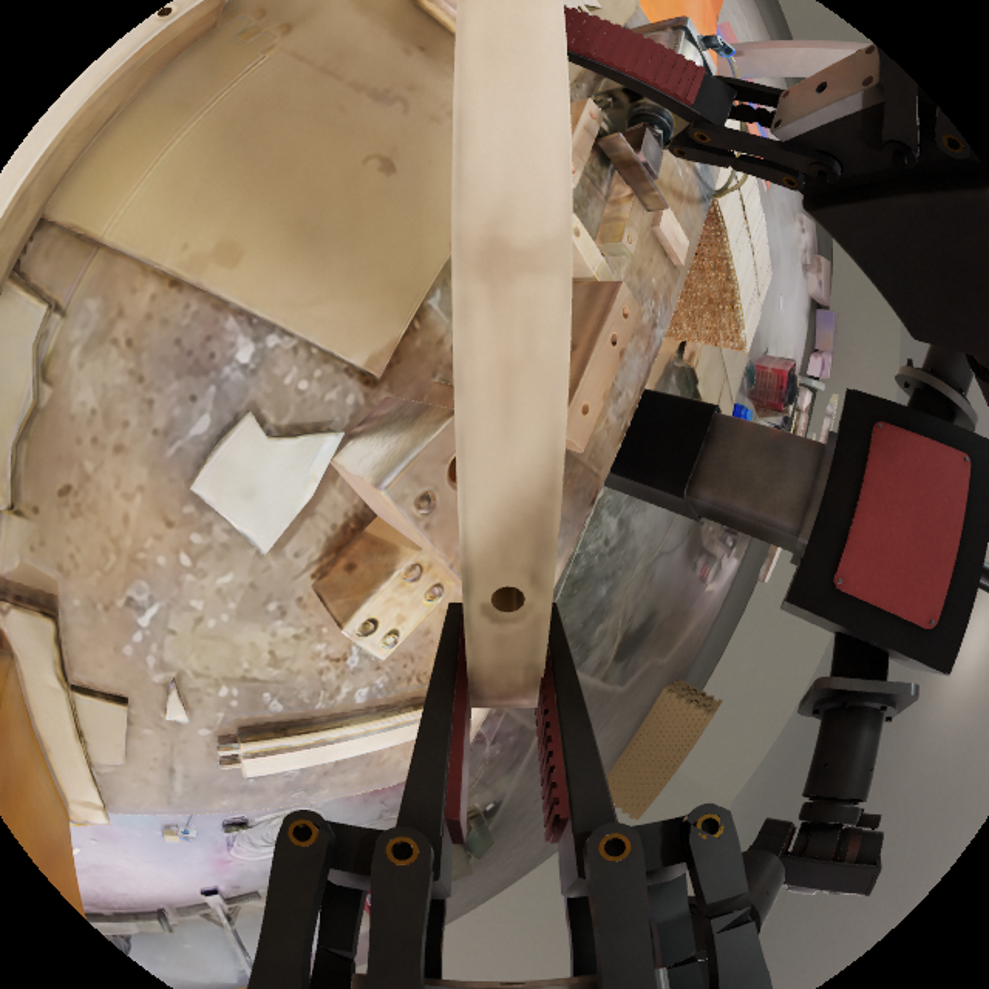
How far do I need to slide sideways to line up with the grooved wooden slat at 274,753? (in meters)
0.184 m left.
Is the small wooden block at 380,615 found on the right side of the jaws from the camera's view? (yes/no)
No.
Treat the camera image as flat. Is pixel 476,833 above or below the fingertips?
Below.
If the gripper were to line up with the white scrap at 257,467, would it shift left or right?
Left.
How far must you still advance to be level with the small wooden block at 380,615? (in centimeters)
9.0 cm.
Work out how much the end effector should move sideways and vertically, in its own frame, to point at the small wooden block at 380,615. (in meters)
0.074 m left; 0.075 m down.
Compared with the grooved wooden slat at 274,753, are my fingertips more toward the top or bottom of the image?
Top.
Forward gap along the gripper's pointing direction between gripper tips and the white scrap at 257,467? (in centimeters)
9.5 cm.
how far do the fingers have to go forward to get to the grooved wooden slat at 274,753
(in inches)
1.7 in.
